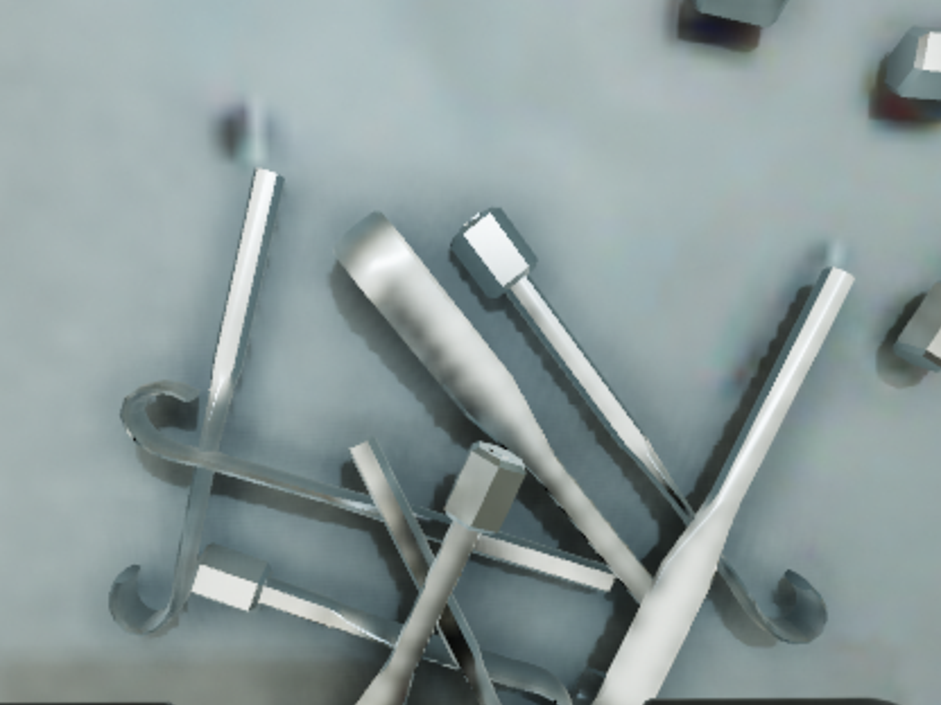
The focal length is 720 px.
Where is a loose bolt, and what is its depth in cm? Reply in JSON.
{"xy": [482, 242], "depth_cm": 12.3}
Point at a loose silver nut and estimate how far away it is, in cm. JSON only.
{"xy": [935, 66], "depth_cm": 11.8}
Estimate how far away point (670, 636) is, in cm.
13.4
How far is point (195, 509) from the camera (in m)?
0.13
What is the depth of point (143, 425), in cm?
12.4
